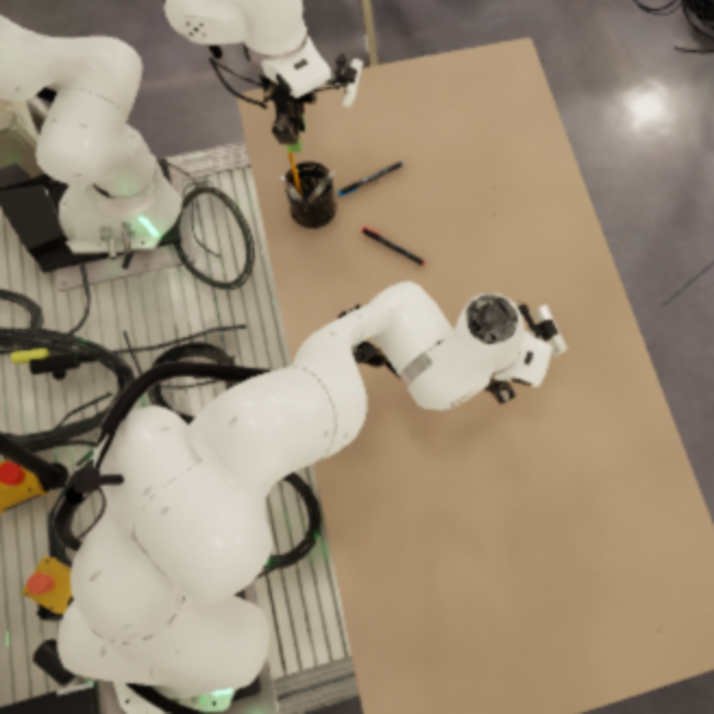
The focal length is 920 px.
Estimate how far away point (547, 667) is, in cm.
139.2
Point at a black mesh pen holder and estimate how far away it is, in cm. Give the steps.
Location: (318, 218)
Opposite edges: (305, 161), (316, 228)
Apparent size = sqrt((316 - 305)^2 + (228 - 161)^2) = 68 px
Real size: about 12.1 cm
Distance = focal length * real size / apparent size = 920 * 12.1 / 68 = 163.7 cm
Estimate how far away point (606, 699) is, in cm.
137.9
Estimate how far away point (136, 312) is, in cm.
172.5
